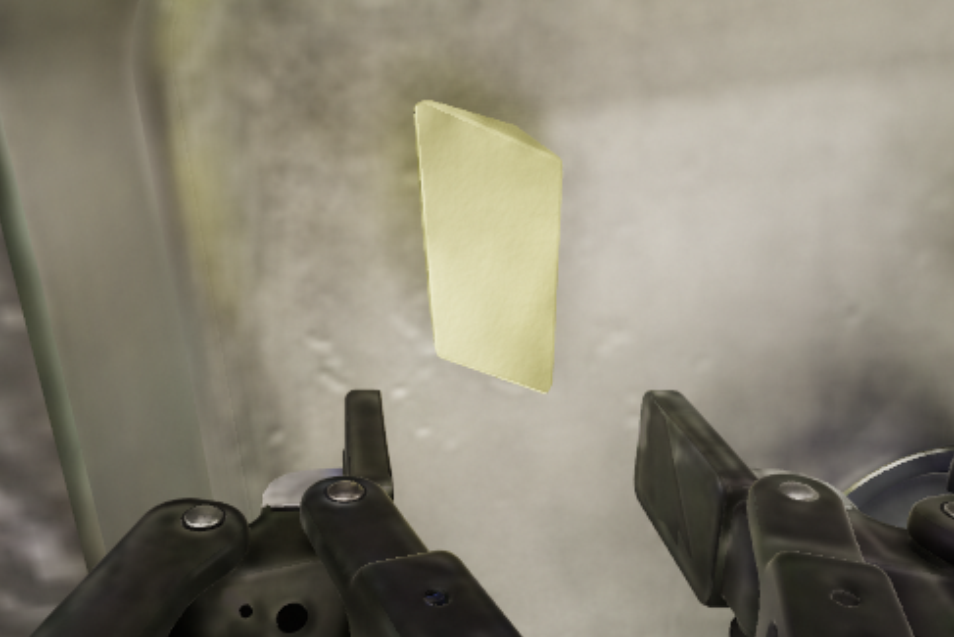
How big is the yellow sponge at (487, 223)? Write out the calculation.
Actual size: about 7.2 cm
Endpoints: (487, 118), (487, 373)
Size in pixels = 373 - 118 = 255 px
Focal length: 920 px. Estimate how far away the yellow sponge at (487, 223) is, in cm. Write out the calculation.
Distance = focal length * actual size / size in pixels = 920 * 7.2 / 255 = 26.0 cm
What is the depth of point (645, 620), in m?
0.36
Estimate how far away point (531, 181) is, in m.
0.26
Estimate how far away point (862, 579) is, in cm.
9.7
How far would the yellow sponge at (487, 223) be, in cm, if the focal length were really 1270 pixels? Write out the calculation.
Distance = focal length * actual size / size in pixels = 1270 * 7.2 / 255 = 35.9 cm
